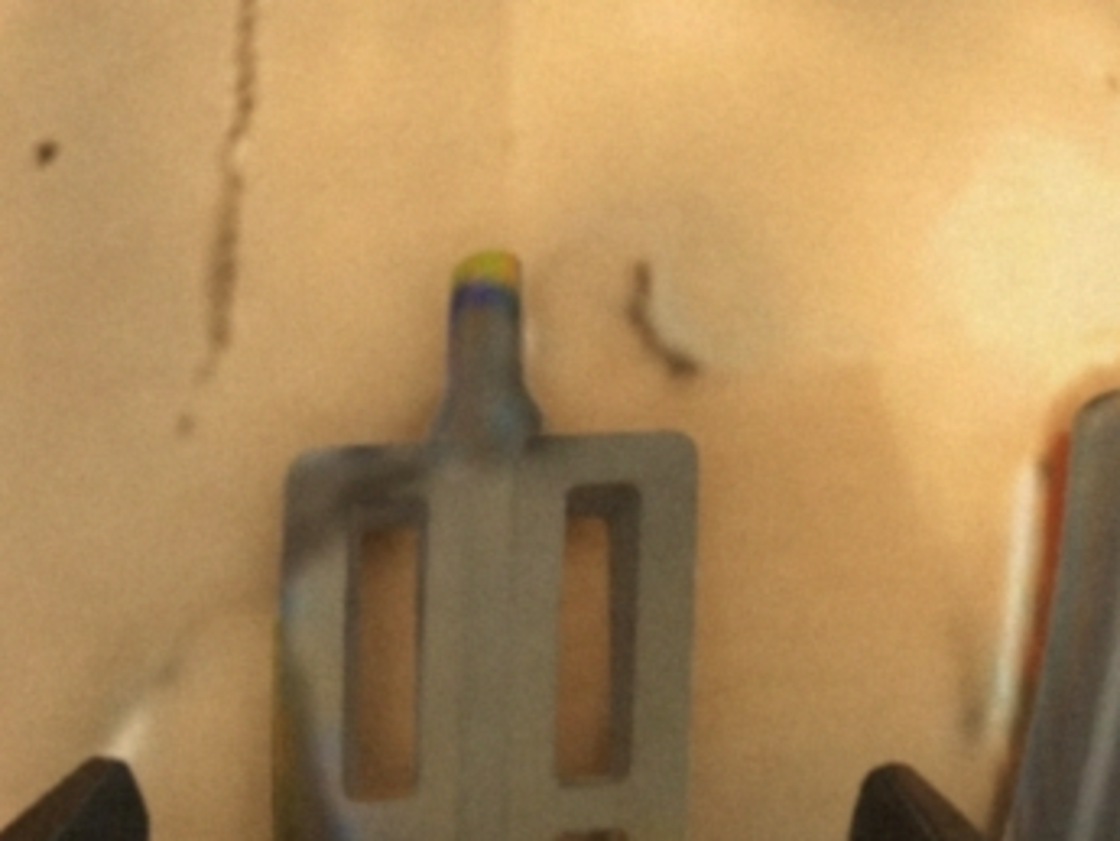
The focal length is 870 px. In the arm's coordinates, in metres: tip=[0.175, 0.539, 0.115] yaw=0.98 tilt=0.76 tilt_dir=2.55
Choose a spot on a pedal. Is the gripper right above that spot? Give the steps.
Pedal: pixel (511, 478)
Spot straight below the gripper: (498, 787)
Gap right in the picture: about 0.001 m
Gap up in the picture: about 0.044 m
Picture right, in the arm's axes = (cos(yaw), sin(yaw)) = (cos(0.98), sin(0.98)) = (0.557, 0.830)
Picture up, in the arm's axes = (-sin(yaw), cos(yaw)) = (-0.830, 0.557)
Move = gap right * picture right + gap up * picture up = 0.001 * (0.557, 0.830) + 0.044 * (-0.830, 0.557) = (-0.036, 0.025) m
Goal = tip + move = (0.175, 0.539) + (-0.036, 0.025) = (0.139, 0.564) m
Distance to move = sqrt((-0.036)^2 + 0.025^2) = 0.044 m
Lined up (within 0.02 m)? 0.044 >= 0.02, so no
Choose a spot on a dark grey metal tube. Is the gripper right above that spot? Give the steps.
Dark grey metal tube: pixel (1105, 761)
Spot straight below the gripper: (498, 787)
Gap right in the picture: about 0.102 m
Gap up in the picture: about -0.004 m
Picture right, in the arm's axes = (cos(yaw), sin(yaw)) = (cos(0.98), sin(0.98)) = (0.557, 0.830)
Picture up, in the arm's axes = (-sin(yaw), cos(yaw)) = (-0.830, 0.557)
Move = gap right * picture right + gap up * picture up = 0.102 * (0.557, 0.830) + (-0.004) * (-0.830, 0.557) = (0.060, 0.082) m
Goal = tip + move = (0.175, 0.539) + (0.060, 0.082) = (0.235, 0.621) m
Distance to move = sqrt(0.060^2 + 0.082^2) = 0.102 m
Lined up (within 0.02 m)? 0.102 >= 0.02, so no
